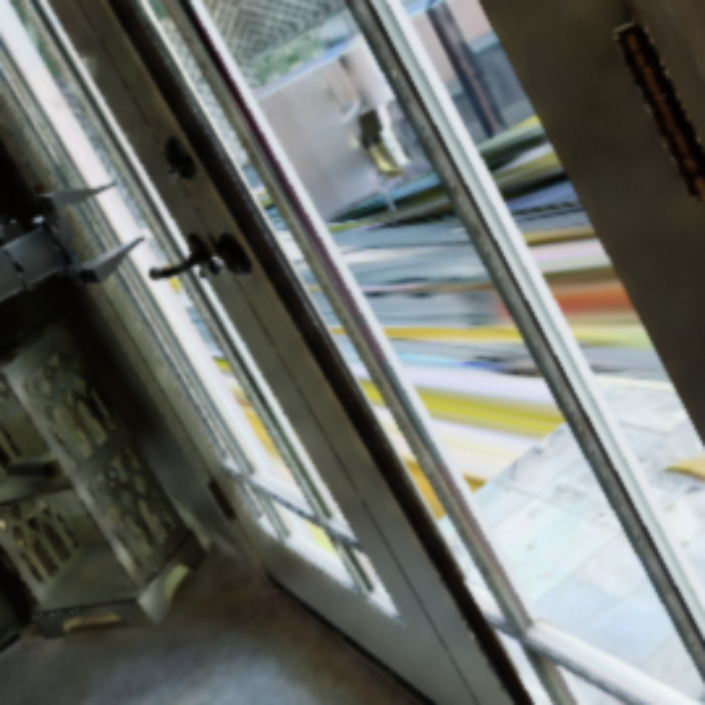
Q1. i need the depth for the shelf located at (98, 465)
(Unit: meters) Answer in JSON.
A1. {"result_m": 2.67}

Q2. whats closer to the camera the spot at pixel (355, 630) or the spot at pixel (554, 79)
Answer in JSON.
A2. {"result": "spot at pixel (554, 79)"}

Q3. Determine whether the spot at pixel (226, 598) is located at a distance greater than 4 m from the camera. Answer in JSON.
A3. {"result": false}

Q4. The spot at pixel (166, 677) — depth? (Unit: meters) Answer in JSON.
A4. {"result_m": 2.46}

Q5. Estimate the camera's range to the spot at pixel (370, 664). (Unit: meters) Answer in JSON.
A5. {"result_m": 2.14}

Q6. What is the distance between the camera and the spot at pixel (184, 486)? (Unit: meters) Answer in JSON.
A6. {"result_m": 2.90}

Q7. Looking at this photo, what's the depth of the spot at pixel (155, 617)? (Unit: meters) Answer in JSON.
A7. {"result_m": 2.70}

